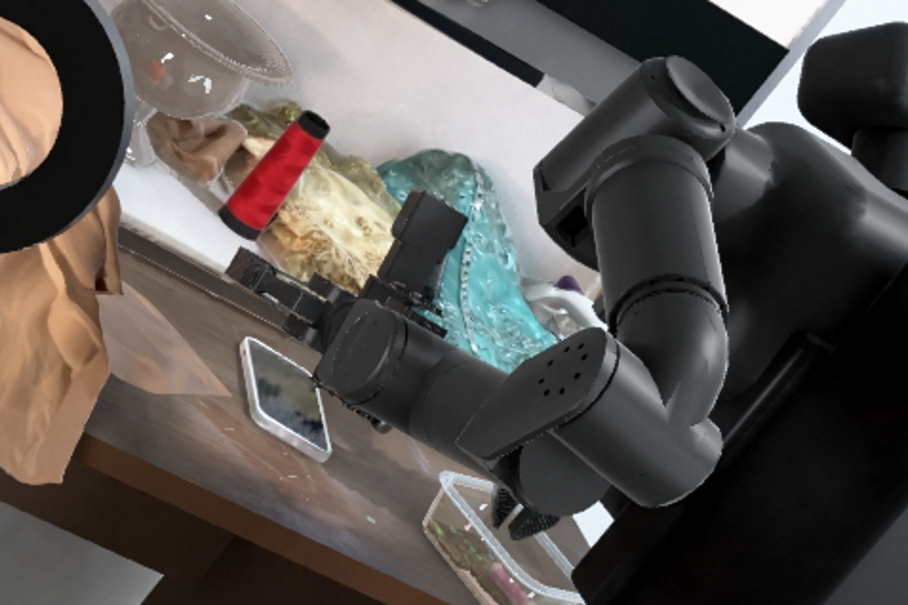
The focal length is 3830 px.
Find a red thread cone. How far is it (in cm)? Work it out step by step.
Position in the image: (263, 189)
Edges: (233, 231), (314, 112)
Span in pixels = √((314 - 233)² + (231 - 112)²) = 144 px
Actual span ≈ 13.3 cm
Depth = focal length · actual span / span in pixels = 3830 · 13.3 / 144 = 353.7 cm
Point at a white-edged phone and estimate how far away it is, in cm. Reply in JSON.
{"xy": [280, 411], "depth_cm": 331.1}
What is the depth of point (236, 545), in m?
3.962
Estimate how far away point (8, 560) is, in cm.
400.9
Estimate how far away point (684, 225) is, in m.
2.689
